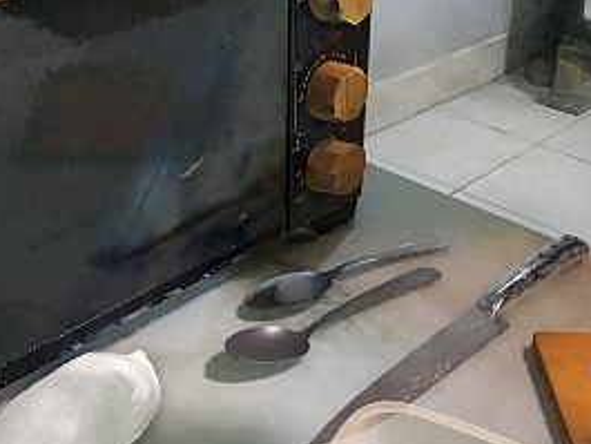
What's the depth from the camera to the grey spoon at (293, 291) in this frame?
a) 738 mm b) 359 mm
a
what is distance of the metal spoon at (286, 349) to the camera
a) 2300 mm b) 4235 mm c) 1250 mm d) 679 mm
d
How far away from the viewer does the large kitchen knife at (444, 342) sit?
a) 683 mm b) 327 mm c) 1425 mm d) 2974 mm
a
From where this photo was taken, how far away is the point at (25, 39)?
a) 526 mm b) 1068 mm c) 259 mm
a
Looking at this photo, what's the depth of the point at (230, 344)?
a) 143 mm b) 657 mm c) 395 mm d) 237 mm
b
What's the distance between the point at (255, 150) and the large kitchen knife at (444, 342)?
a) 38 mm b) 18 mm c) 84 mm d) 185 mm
d
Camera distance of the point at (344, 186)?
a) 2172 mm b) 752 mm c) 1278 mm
b
